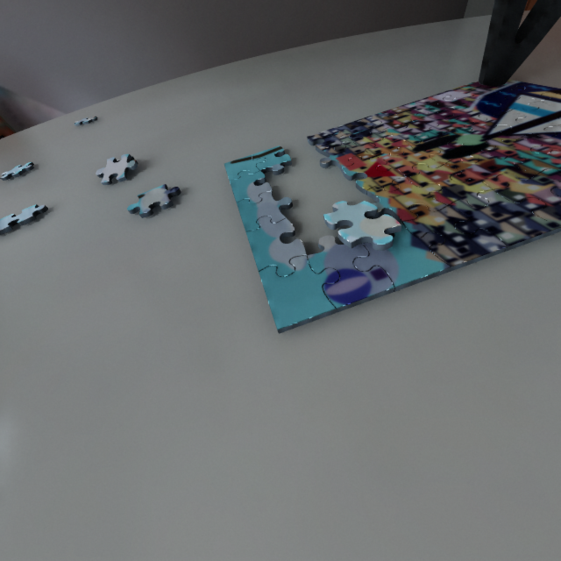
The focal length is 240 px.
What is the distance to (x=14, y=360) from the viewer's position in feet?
0.222

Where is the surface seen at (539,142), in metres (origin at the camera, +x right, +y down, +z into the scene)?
(0.088, -0.047, 0.081)

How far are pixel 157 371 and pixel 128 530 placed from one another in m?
0.027

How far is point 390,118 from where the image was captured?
11.5 centimetres

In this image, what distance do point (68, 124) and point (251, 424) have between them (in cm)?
39.8

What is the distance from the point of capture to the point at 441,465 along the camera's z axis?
38 mm

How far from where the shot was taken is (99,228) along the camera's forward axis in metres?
0.107

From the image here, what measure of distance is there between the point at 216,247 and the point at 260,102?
16.2 centimetres

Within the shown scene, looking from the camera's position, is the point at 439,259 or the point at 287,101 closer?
the point at 439,259

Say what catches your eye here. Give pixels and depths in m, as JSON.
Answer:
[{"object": "colourful jigsaw puzzle", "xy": [490, 196], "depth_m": 0.069}]

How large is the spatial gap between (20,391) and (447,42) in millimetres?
327

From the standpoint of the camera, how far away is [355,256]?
2.54 inches

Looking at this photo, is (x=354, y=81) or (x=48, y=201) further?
(x=354, y=81)

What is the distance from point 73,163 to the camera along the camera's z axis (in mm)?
177

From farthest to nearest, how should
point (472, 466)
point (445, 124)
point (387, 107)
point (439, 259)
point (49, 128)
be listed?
point (49, 128)
point (387, 107)
point (445, 124)
point (439, 259)
point (472, 466)

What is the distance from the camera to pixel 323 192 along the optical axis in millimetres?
91

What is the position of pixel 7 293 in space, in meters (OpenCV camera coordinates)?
(-0.102, 0.005, 0.089)

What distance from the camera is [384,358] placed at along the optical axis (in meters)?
0.049
